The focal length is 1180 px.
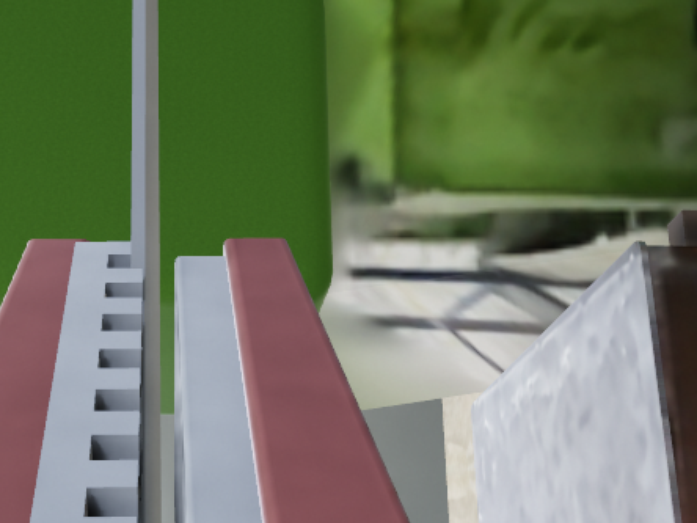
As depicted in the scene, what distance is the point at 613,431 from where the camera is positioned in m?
0.760

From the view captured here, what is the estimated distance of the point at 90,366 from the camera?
0.177ft

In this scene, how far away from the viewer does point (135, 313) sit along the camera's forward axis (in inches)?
2.35

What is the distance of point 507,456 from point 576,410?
0.538 feet

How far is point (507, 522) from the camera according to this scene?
3.181 feet

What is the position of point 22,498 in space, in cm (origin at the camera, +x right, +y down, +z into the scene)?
(-1.3, 0.9, 4.4)

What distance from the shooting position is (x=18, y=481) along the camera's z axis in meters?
0.045

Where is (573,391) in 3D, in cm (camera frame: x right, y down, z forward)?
(15.3, 9.0, 83.2)

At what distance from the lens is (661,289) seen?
0.727 metres

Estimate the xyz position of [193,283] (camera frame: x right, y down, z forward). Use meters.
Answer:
(-0.009, 0.001, 0.066)

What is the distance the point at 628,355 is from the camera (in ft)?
2.432

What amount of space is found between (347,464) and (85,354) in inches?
0.58

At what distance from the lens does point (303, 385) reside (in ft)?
0.179

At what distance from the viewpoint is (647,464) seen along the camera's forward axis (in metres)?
0.707
